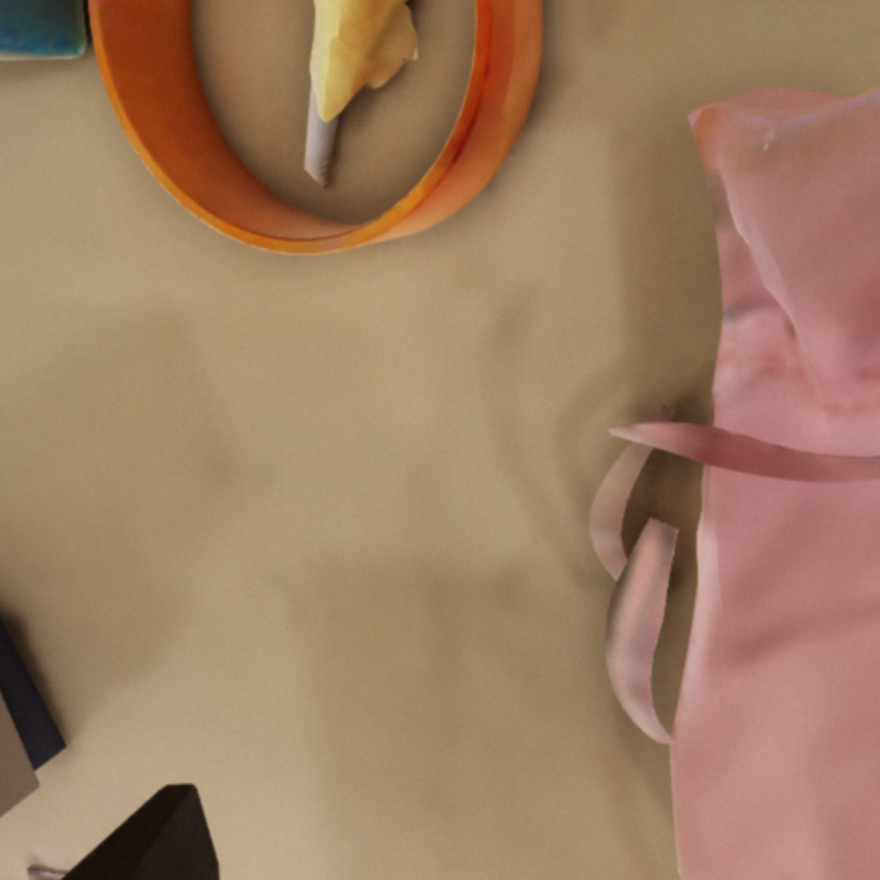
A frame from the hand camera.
remaining stroke from fingertips to the yellow crumpled scrap at (369, 27):
7.4 cm
the orange ring at (140, 70) left or right of hand:
left
the yellow crumpled scrap at (369, 27) offset left or right of the jaws:
left 2.0 cm
TCP approach distance the orange ring at (140, 70):
8.1 cm
gripper tip distance to the point at (209, 498):
10.1 cm
